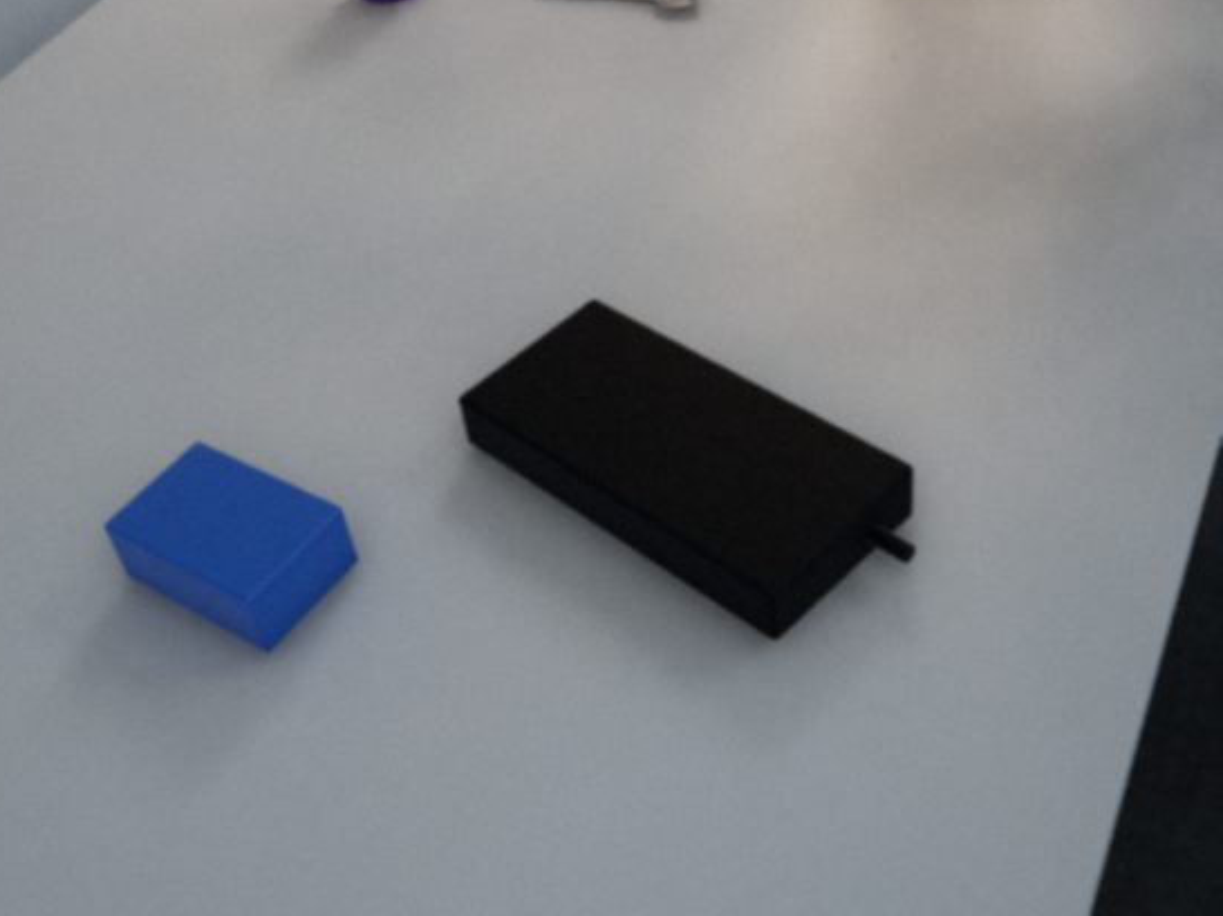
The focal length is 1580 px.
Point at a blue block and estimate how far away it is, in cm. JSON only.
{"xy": [283, 536], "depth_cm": 66.2}
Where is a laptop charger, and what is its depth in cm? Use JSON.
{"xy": [809, 489], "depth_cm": 64.1}
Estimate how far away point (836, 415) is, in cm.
71.3
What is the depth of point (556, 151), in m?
0.911
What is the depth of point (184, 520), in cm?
67.9
